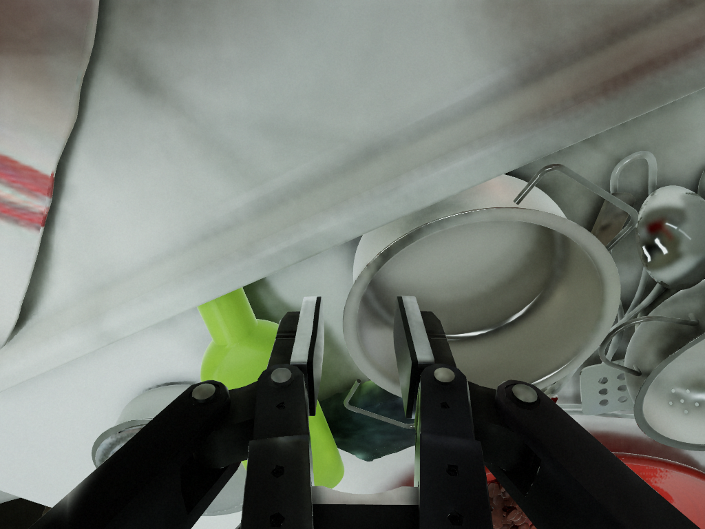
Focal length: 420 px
[request] The metal utensil at pixel column 591, row 405: does the gripper go up or down in its camera picture to point straight at it?
[reply] down
[request] Going 0.71 inches along the direction the fingers point: short of the metal utensil at pixel column 591, row 405 still? True or false?
[reply] true
[request] Distance between end-effector fingertips and pixel column 442, row 235 (inches)? Roughly is fine. Leave out the unit.
[reply] 2
[request] Tell me whether the metal utensil at pixel column 591, row 405 sits left of the fingers. True or false?
[reply] false
[request] Q: in the end effector's frame, how should the end effector translate to align with pixel column 684, row 191 (inches)? Roughly is fine. Leave out the unit. Count right and up as positive.
[reply] (+5, +2)
[request] Pixel column 213, row 90 closer than 8 inches to the fingertips? True or false?
[reply] true
